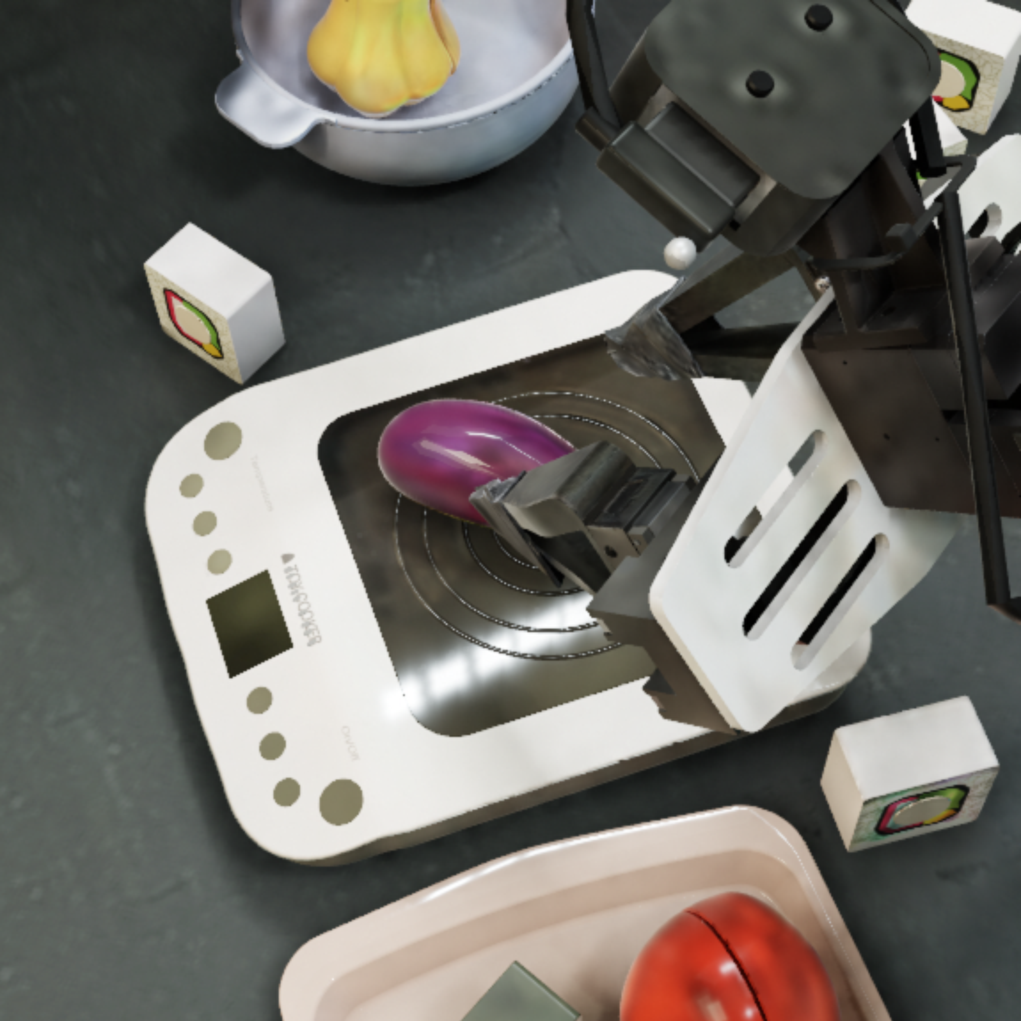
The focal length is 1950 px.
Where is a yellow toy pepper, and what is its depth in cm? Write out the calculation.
Position in the image: (389, 70)
Opposite edges: (307, 58), (451, 58)
Size in the image = 451 − 307 = 144 px
Real size ≈ 5.0 cm
Depth = focal length × real size / size in the image = 1950 × 5.0 / 144 = 67.7 cm
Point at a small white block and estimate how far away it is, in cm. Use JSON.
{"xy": [902, 792], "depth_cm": 50.7}
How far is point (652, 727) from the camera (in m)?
0.525
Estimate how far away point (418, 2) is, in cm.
65.0
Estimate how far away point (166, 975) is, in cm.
53.8
